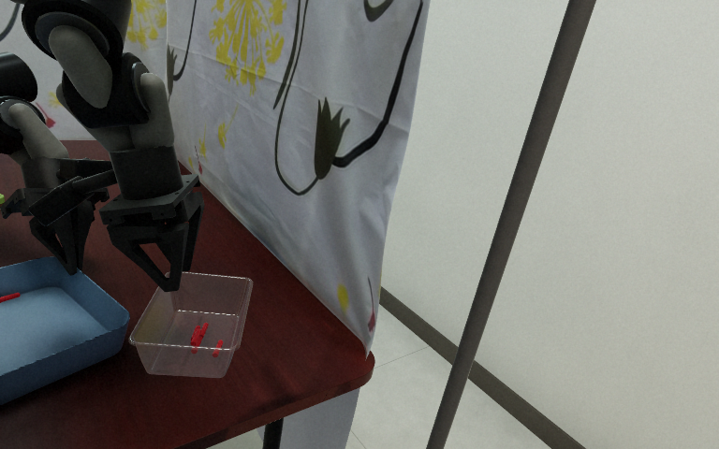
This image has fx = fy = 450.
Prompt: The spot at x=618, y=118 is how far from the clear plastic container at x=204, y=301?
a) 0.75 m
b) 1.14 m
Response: b

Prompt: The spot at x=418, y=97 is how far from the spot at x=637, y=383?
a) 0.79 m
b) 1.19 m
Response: b

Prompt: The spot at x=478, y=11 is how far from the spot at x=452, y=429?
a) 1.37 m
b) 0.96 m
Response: a

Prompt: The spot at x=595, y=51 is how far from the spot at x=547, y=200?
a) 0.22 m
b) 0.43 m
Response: b

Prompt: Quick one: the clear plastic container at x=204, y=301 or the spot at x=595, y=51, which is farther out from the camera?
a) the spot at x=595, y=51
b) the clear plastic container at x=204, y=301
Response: a

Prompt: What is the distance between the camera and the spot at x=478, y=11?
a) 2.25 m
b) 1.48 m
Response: b

